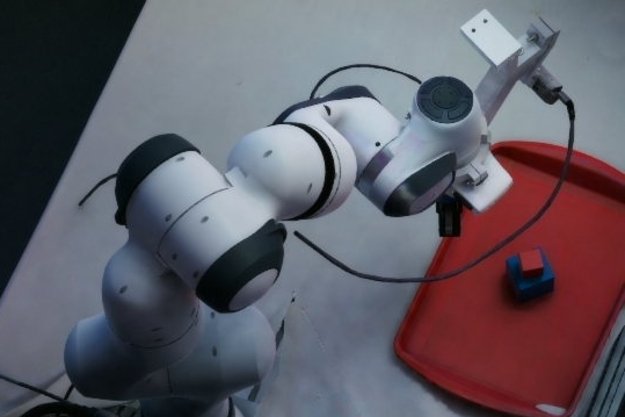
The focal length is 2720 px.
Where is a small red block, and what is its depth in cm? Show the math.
Position in the image: (529, 266)
Edges: (528, 250), (533, 277)
Apparent size = √((533 - 528)² + (277 - 250)²) = 27 px
Real size ≈ 3.8 cm
Depth = focal length · real size / apparent size = 2720 · 3.8 / 27 = 382.8 cm
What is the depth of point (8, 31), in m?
4.774
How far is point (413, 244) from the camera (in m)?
3.730
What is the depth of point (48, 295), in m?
3.743
